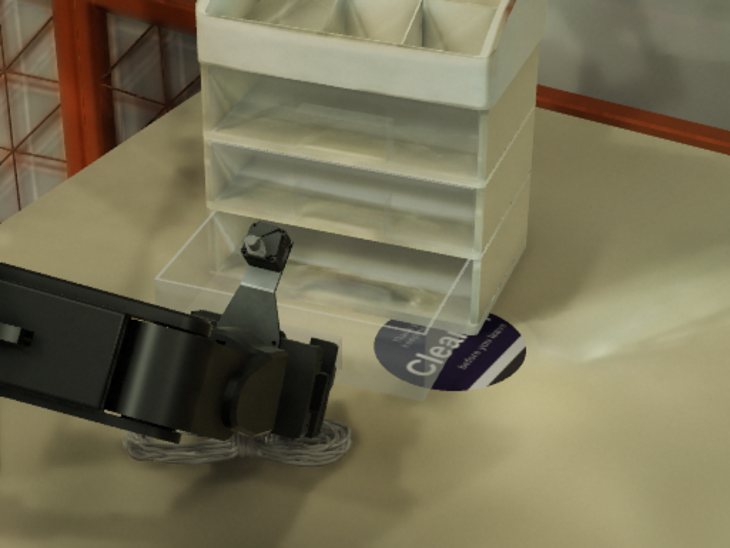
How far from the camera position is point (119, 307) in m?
1.07

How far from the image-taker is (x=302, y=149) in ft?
4.49

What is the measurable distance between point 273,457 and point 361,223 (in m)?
0.23

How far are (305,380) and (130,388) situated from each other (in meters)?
0.17

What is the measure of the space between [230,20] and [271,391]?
308mm

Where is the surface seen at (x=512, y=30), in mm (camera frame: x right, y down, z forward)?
(108, -178, 1308)

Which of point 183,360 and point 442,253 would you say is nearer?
point 183,360

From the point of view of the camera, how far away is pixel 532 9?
1.35 meters

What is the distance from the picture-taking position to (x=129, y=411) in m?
1.06

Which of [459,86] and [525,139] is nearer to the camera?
[459,86]

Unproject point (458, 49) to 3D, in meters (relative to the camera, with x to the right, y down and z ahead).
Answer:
(0.070, -0.168, 1.336)

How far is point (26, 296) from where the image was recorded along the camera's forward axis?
3.481ft

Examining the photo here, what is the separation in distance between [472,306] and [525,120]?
0.16m

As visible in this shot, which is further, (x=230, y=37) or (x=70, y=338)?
(x=230, y=37)

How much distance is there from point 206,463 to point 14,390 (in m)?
0.23

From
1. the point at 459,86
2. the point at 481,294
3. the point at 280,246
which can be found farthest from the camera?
the point at 481,294

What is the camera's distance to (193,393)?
1076mm

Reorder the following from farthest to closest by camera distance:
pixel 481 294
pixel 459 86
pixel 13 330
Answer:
pixel 481 294
pixel 459 86
pixel 13 330

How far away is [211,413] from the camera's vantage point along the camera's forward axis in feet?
3.64

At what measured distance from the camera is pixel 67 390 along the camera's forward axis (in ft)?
3.47

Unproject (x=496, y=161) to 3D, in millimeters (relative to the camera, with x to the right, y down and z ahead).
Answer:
(100, -85, 1351)

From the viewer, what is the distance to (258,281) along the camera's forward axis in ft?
3.99

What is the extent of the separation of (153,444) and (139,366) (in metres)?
0.20
